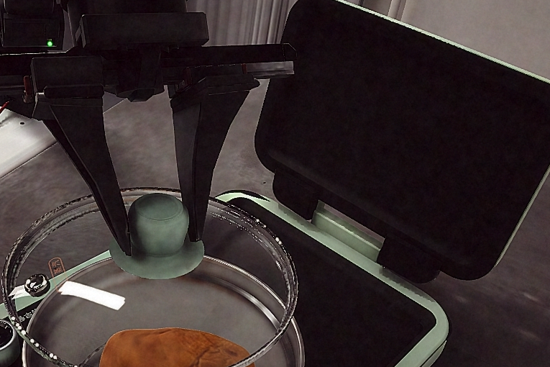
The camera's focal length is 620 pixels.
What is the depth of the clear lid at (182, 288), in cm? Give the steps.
True size ≈ 15.2 cm
Edge pixels: (2, 288), (298, 288)
Size in the image = 298 − 2 = 296 px
Distance = focal length × true size / size in the image = 620 × 15.2 / 296 = 31.8 cm
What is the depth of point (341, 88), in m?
0.55
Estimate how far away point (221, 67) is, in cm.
31.1
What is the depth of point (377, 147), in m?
0.54
